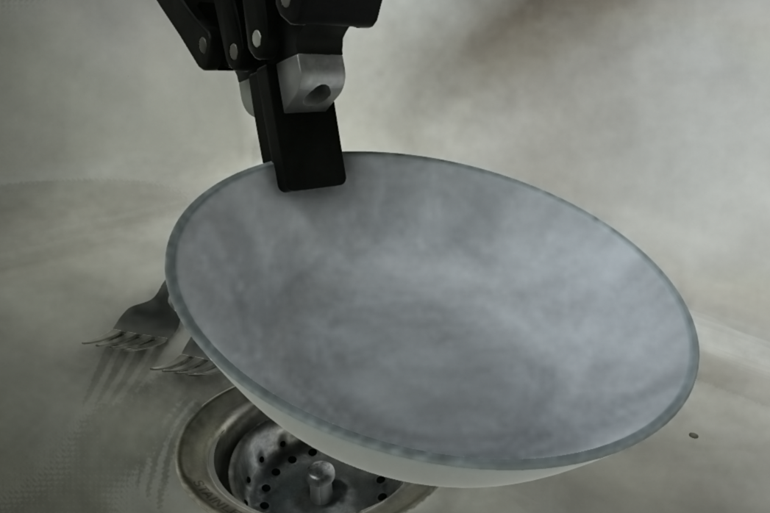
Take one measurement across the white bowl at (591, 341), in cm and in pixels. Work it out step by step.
Physical size ≈ 13.0 cm
Edge pixels: (165, 255), (693, 387)
Size in the image = √((693 − 165)² + (387 − 255)²) = 544 px
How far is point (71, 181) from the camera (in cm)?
48.0
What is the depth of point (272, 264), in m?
0.232
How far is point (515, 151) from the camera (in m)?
0.469
